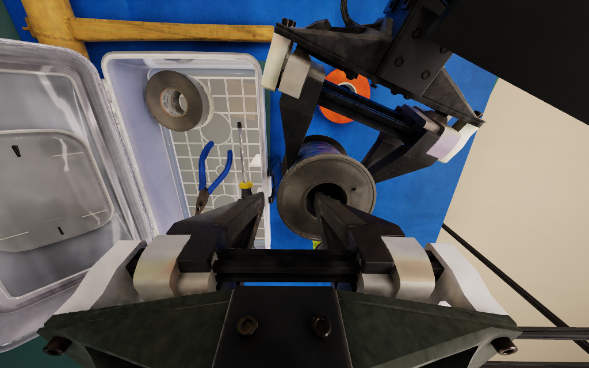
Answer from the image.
Q: What's the z-distance of pixel <0, 176> from the camera? Give it in inches. Format: JSON
A: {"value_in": 8.7}
Q: What distance is the white tape roll seen at <209, 119> from the camera at? Give it in inches. Format: JSON
A: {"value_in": 11.4}
Q: What is the depth value of pixel <186, 247>? Give it in inches. Format: JSON
A: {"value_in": 3.0}
Q: depth of the gray tape roll seen at <161, 108>
Give it in inches. Format: JSON
A: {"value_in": 10.2}
Q: Give the depth of the wooden mallet seen at <49, 16> relative to the camera. Give it in inches. Format: JSON
A: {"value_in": 8.9}
Q: For pixel <391, 228> and the blue-handled pliers seen at <202, 185>, which is farther from the camera? Format: JSON
A: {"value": "blue-handled pliers seen at <202, 185>"}
